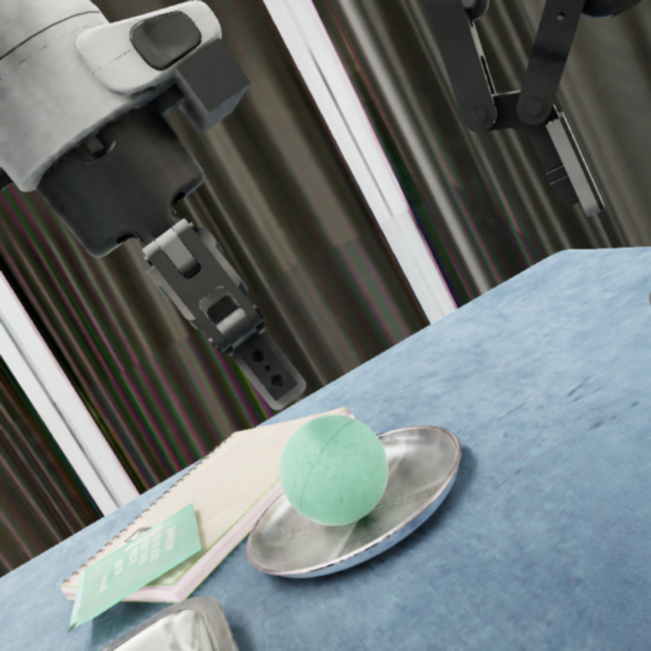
camera depth of the green packet at (119, 567): 487 millimetres
more remote of the spot at (543, 551) and the green ball at (313, 476): the green ball at (313, 476)
the green packet at (119, 567) to the green ball at (313, 476) straight line: 175 millimetres
the spot at (173, 564) camera distance: 456 millimetres
lens-to-spot at (258, 531) distance: 450 millimetres
the spot at (557, 374) z distance from camera: 479 millimetres
the spot at (642, 391) depth (from camera): 404 millimetres
